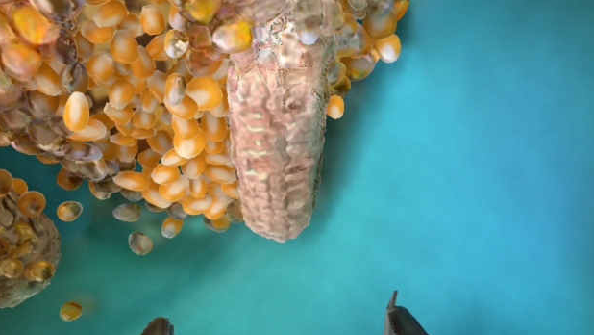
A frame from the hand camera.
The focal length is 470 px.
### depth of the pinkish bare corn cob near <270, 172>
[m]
About 0.149 m

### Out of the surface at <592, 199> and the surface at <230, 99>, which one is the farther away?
The surface at <230, 99>

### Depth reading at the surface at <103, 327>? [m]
About 0.199 m

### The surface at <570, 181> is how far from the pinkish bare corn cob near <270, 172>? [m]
About 0.083 m

